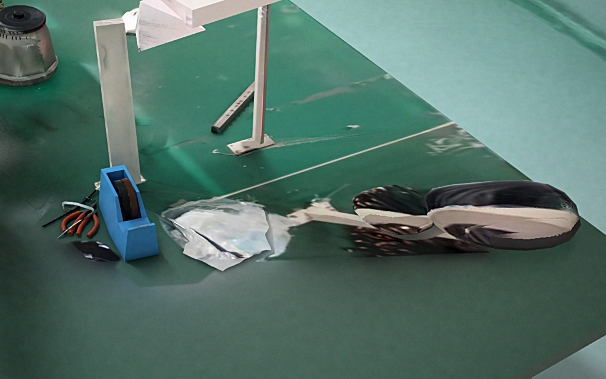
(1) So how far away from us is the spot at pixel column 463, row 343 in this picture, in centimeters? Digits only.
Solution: 254
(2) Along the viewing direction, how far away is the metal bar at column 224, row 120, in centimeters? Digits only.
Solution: 308
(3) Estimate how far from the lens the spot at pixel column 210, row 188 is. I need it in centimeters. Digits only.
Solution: 289
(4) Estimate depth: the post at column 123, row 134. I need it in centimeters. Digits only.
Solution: 281
